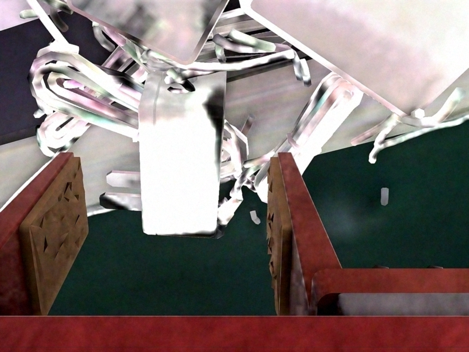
Aligning with the point at (85, 246). Lateral correction? Vertical correction (centimeters)? A rough figure will do. Answer in a sentence.
=> I'd say 5 cm to the left and 6 cm down.
left/right distance from the fingertips to the point at (244, 162)
Measure in centimeters. A rough figure will do. Tell me briefly.
=> For the point at (244, 162): 2 cm to the right.
For this image, determine the depth of the point at (99, 90). Measure in centimeters. A rough figure will do. Tell me briefly.
=> Looks like 16 cm.
Must the end effector translate rightward to align with the point at (99, 90)? Answer yes or no.
=> no
up or down, tool frame, gripper line to the point at (99, 90), how far
Measure in centimeters. A rough figure will do. Answer in a sentence.
=> Offset is 2 cm up.
